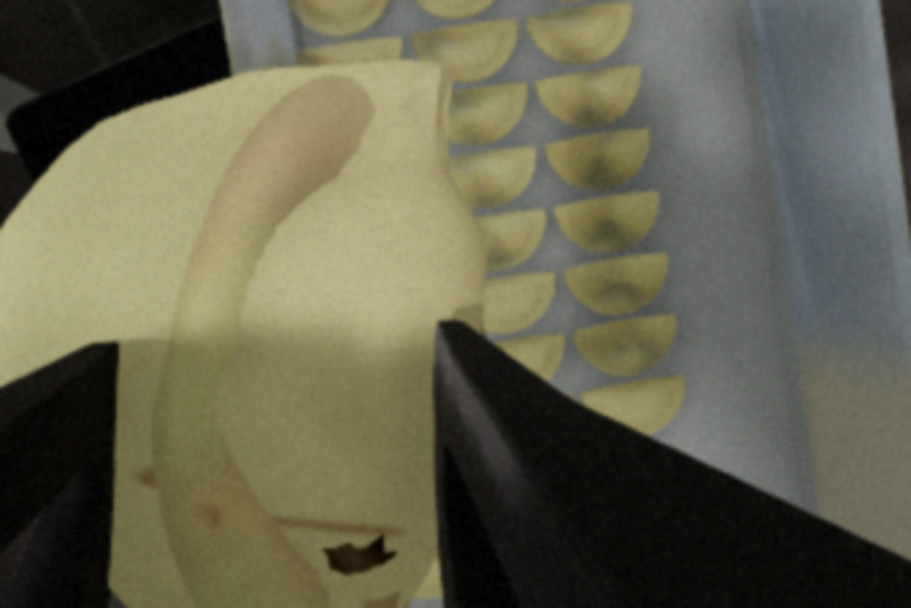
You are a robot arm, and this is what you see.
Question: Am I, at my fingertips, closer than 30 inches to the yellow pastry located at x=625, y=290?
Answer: yes

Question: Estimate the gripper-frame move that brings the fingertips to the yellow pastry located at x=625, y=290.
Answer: 5.2 inches to the right; 6.5 inches down; 11.9 inches forward

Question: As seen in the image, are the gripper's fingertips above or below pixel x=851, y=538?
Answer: above

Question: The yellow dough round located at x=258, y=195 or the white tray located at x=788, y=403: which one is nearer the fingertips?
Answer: the yellow dough round

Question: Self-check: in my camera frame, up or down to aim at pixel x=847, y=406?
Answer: down

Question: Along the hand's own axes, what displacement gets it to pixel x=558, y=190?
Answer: 4.0 inches to the right; 5.1 inches down; 13.1 inches forward

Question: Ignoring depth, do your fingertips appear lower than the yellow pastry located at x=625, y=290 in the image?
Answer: yes

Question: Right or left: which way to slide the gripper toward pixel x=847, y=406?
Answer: right

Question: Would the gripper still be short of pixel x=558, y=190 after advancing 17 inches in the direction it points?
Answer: no

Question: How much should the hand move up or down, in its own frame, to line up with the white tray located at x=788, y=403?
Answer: 8.8 inches down

